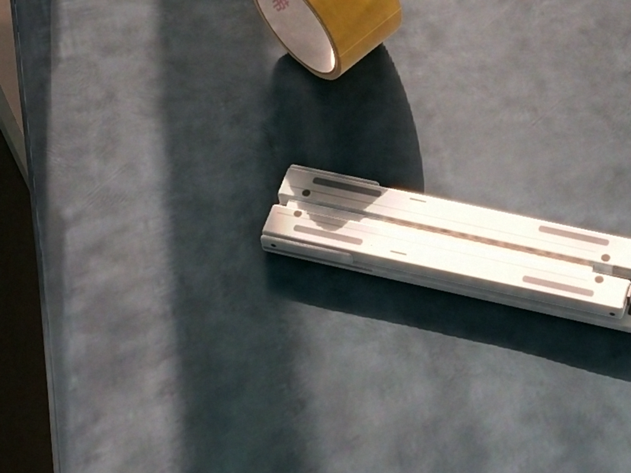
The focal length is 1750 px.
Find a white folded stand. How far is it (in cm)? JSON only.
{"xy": [548, 259], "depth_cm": 106.0}
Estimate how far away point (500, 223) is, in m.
1.073
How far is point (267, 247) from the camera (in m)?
1.090
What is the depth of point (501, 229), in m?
1.071
